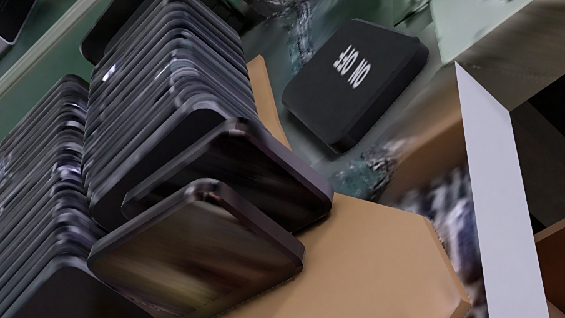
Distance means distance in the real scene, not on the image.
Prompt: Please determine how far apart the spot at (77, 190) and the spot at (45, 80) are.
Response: 60.8 cm

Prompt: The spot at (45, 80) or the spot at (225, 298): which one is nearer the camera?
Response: The spot at (225, 298)

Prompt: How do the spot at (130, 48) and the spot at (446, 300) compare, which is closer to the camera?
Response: The spot at (446, 300)

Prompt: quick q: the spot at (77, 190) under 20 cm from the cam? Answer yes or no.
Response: No

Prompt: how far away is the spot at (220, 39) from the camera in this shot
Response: 57.6 cm

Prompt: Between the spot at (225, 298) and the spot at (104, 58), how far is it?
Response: 24.2 cm

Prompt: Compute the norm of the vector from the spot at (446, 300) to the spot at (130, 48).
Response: 31.3 cm

